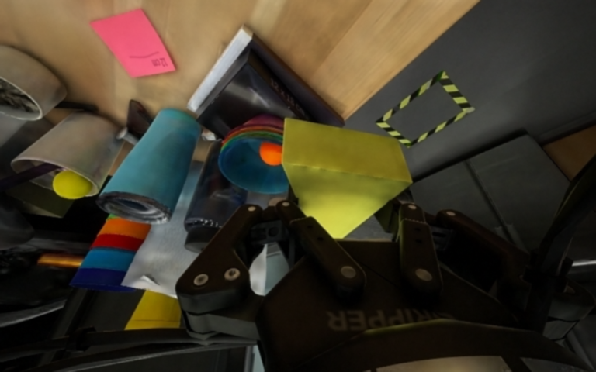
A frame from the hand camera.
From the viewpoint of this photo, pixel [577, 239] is 1211 millimeters away.
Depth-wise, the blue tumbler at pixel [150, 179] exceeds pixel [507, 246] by 185 millimeters.
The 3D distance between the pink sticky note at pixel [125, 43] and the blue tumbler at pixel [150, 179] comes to 179 millimeters.
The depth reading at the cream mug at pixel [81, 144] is 327 millimeters.
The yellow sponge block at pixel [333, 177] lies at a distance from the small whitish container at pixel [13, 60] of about 451 millimeters.
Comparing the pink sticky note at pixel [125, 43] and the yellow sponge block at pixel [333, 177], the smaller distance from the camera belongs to the yellow sponge block.
